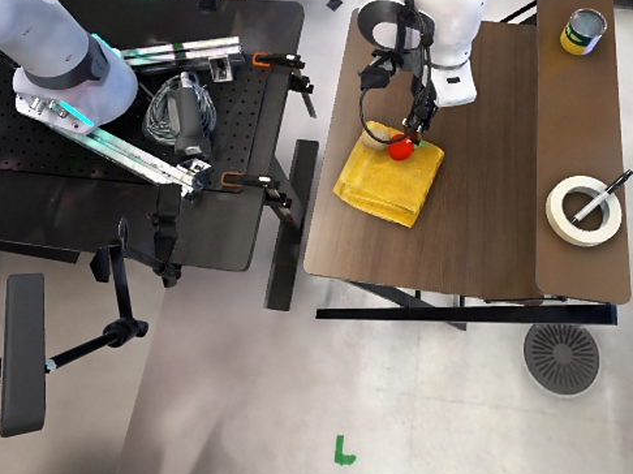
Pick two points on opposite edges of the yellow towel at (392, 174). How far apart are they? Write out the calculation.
Actual size ~ 17.1 cm
Edges: (349, 156), (428, 190)
Size in the image = sqrt((428 - 349)**2 + (190 - 156)**2) = 86 px
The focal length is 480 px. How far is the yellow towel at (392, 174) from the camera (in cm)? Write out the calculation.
Distance from the camera = focal length * actual size / size in the image = 480 * 17.1 / 86 = 95.4 cm
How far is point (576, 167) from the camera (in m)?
0.839
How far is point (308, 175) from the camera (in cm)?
165.6
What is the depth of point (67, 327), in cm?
155.9
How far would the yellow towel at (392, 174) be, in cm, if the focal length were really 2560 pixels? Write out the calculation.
Distance from the camera = focal length * actual size / size in the image = 2560 * 17.1 / 86 = 509.0 cm
